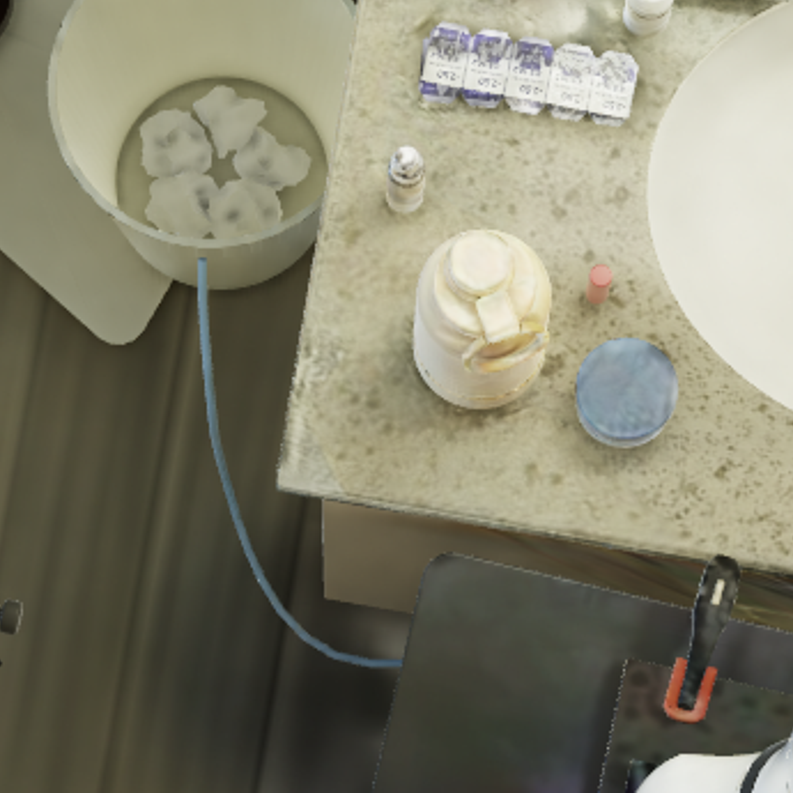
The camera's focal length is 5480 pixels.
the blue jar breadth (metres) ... 0.07
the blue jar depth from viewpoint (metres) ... 3.79
